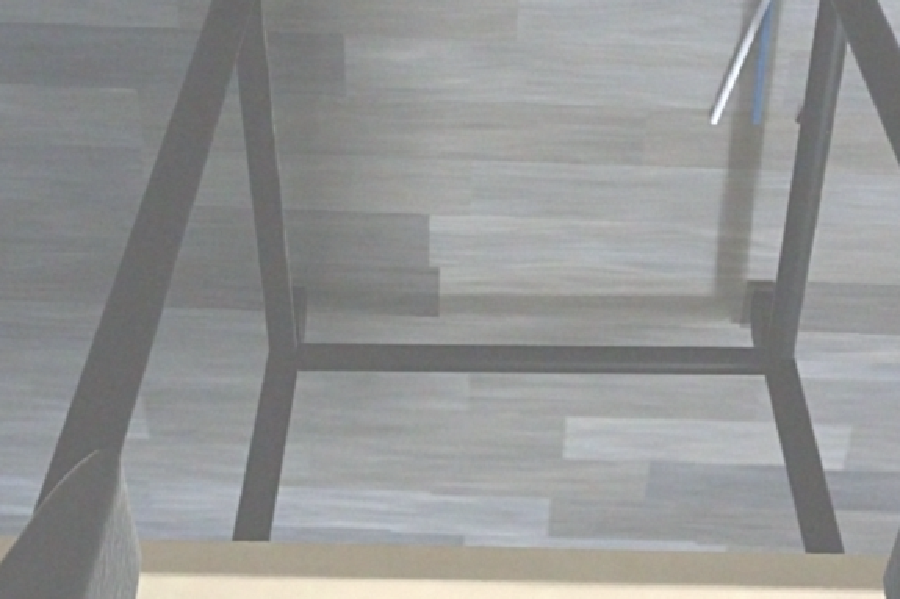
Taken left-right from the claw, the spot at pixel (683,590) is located 3.1 inches to the right.
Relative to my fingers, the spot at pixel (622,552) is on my right.
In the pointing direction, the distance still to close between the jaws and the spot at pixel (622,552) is 8.8 inches.
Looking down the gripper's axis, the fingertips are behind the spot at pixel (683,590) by 8.2 inches.
